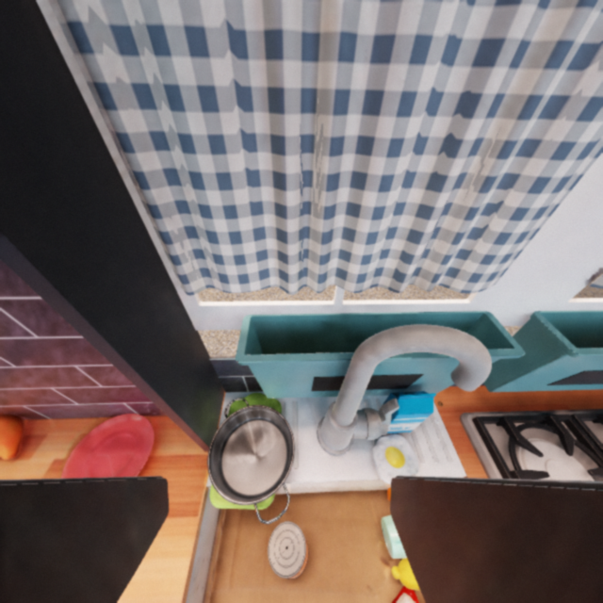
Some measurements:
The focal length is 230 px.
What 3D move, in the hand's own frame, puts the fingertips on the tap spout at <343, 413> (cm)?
right by 4.9 cm; down by 7.2 cm; forward by 15.9 cm
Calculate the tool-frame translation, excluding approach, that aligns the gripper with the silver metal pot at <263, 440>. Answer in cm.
left by 4.3 cm; down by 14.3 cm
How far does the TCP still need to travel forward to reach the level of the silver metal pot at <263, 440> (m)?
around 0.215 m
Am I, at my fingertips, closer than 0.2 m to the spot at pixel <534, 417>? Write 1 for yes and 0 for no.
0
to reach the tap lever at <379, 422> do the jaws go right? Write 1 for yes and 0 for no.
1
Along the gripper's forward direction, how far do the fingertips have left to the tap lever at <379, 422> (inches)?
around 7.6 in
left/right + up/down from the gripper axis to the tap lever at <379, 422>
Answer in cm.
right by 9.9 cm; down by 10.5 cm
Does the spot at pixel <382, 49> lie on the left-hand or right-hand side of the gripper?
right
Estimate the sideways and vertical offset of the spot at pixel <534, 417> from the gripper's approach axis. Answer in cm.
right by 32.7 cm; down by 12.5 cm
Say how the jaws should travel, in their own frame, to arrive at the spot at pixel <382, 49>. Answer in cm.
right by 4.2 cm; up by 16.6 cm; forward by 4.9 cm
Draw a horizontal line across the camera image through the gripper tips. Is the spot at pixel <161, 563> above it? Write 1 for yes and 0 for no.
0
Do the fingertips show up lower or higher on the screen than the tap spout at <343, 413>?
lower
